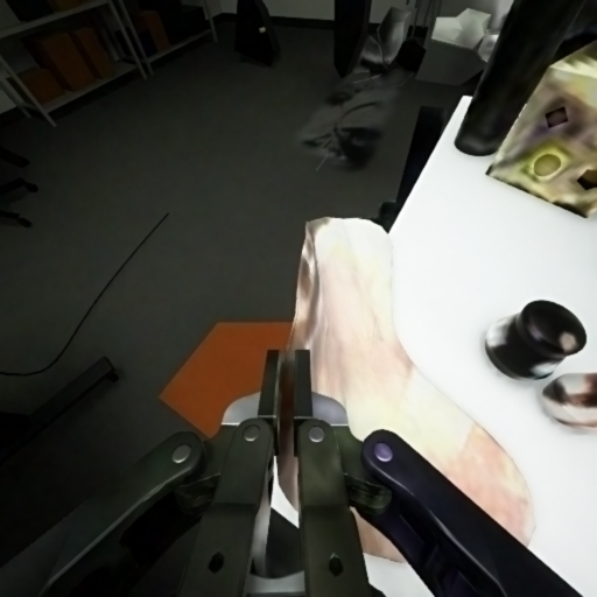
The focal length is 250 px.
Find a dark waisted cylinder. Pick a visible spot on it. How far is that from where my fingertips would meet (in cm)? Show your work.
Where the fingertips would meet: pixel (289, 366), depth ≈ 12.2 cm
Dark waisted cylinder: pixel (559, 331), depth ≈ 20.5 cm
Forward = object depth - fingertip depth = 20.5 - 12.2 = 8.3 cm
Right of the fingertips ≈ 21.5 cm
Down from the fingertips ≈ -0.6 cm
Distance = √(forward² + right² + down²) = √(8.3² + 21.5² + (-0.6)²) = 23.1 cm
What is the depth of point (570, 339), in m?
0.20
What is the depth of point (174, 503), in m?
0.08
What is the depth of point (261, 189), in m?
1.49
